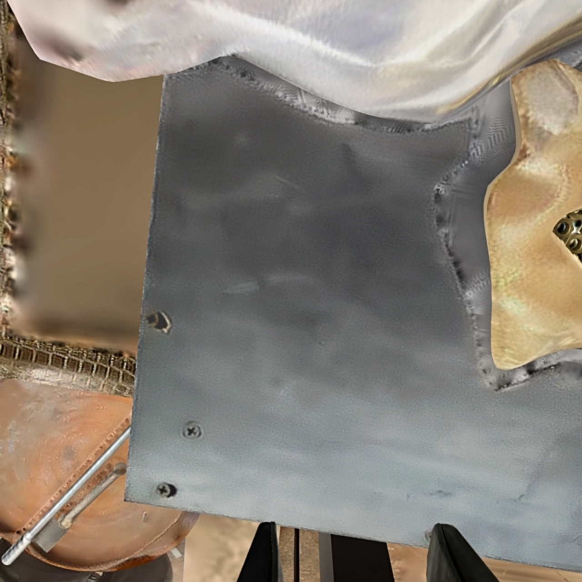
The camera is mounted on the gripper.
So how much further back is the long steel rod at [16, 546] than the spot at pixel [423, 96], then? (Unit: centimetres) Just the number.

47.7

So how much further back is the spot at pixel [99, 545] than the spot at pixel [509, 275], then? (Unit: centimetres) Just the number.

46.1

So how much further back is the spot at pixel [572, 246] than the spot at pixel [294, 72], then? (Unit: centimetres) Just the number.

3.4

So how much further back is the spot at pixel [16, 479] than the spot at pixel [335, 46], then? (Unit: centimetres) Just the number.

48.5

